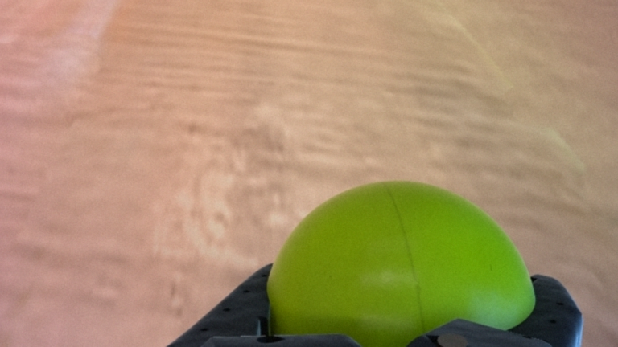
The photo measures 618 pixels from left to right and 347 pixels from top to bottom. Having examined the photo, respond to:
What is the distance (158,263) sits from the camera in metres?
0.274

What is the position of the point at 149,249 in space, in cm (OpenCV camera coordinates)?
(-6.1, 2.9, 27.7)

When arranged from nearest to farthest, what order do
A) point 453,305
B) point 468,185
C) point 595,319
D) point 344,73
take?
point 453,305, point 595,319, point 468,185, point 344,73

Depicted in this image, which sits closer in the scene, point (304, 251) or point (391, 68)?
point (304, 251)

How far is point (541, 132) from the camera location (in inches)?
11.81

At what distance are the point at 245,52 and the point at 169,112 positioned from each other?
0.143ft

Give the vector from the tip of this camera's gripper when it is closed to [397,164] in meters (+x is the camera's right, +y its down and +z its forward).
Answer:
(0.027, -0.029, 0.104)

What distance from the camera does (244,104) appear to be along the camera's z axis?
306mm

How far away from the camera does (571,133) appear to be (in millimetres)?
300

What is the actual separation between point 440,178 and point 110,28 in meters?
0.161

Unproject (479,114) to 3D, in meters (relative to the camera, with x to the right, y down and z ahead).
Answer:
(0.072, -0.025, 0.304)

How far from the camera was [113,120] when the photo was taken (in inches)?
11.93

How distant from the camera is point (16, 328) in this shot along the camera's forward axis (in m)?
0.263

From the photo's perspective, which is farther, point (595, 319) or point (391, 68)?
point (391, 68)

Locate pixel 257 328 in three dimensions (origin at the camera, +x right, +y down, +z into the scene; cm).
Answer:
(-1.0, 3.1, 14.6)

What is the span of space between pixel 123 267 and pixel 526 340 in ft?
0.620

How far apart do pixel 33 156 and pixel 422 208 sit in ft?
0.654

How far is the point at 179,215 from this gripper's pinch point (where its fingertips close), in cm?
11.1

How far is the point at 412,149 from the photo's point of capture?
0.297 metres

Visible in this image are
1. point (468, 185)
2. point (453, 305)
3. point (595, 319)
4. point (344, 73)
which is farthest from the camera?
point (344, 73)

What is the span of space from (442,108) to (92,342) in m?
0.167

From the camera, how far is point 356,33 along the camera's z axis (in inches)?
12.75

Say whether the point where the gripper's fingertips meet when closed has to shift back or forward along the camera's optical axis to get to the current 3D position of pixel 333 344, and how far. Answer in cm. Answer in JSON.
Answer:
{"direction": "back", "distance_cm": 7.7}

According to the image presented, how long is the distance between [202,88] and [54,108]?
63mm

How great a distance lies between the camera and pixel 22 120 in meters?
0.303

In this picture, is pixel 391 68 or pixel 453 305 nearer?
pixel 453 305

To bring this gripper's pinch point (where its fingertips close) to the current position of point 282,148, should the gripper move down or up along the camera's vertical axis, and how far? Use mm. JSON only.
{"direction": "up", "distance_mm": 36}
